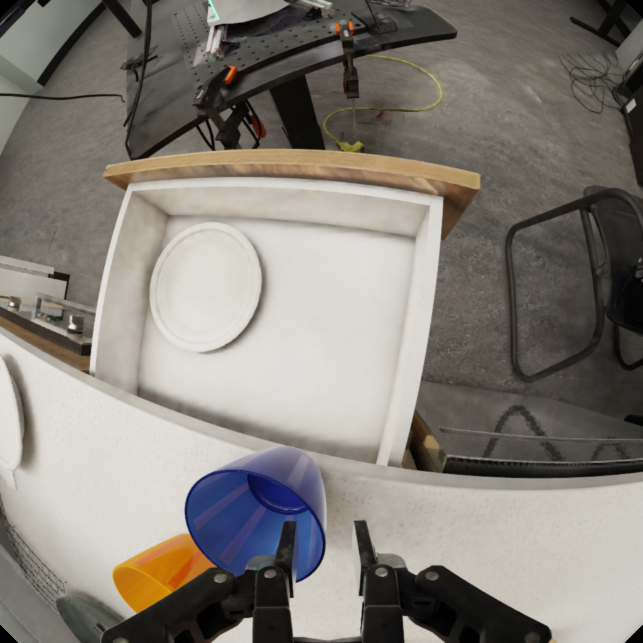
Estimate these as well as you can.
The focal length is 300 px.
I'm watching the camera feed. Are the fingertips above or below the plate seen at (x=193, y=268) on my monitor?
The fingertips appear below the plate seen at (x=193, y=268) in the picture.

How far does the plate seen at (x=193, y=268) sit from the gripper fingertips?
About 37.5 centimetres from the plate seen at (x=193, y=268).

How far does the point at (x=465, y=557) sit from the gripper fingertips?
About 15.3 centimetres from the point at (x=465, y=557).

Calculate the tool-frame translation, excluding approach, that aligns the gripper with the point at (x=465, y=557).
Move the gripper 11.7 centimetres to the right and 8.4 centimetres down.

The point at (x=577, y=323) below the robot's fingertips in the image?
No.

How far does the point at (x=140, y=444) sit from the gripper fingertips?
About 19.1 centimetres from the point at (x=140, y=444).

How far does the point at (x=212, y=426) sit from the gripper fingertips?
About 14.7 centimetres from the point at (x=212, y=426).

